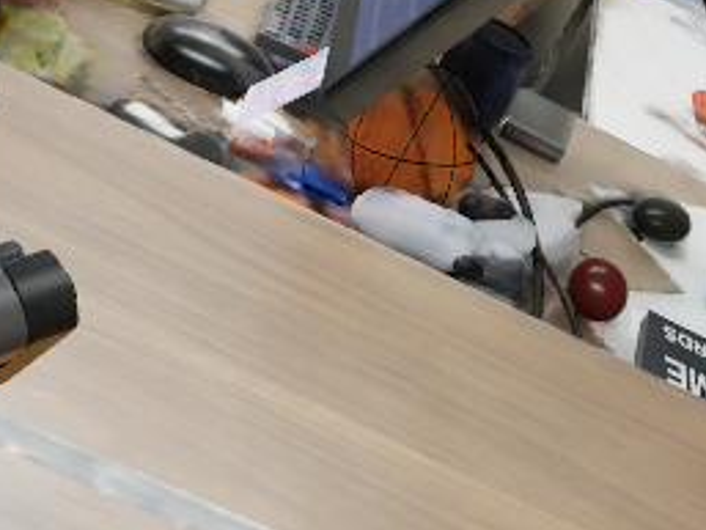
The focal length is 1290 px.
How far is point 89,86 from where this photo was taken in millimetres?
1015

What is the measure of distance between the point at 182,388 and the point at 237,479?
0.05 m

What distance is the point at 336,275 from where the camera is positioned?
2.191 ft

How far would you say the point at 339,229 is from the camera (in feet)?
2.33

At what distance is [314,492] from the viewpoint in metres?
0.52

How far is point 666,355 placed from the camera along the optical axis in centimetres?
102.1

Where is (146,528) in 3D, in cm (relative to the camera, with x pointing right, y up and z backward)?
(-7.5, -9.6, -46.4)

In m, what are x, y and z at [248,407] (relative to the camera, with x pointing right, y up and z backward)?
(-0.044, -0.061, -0.547)

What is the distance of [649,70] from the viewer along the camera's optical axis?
1.87 meters

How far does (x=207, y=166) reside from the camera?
704 mm

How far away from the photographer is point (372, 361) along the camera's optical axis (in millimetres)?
617

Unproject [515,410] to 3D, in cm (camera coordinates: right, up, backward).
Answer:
(8.1, -7.3, -63.5)

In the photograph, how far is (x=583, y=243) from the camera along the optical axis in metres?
1.17
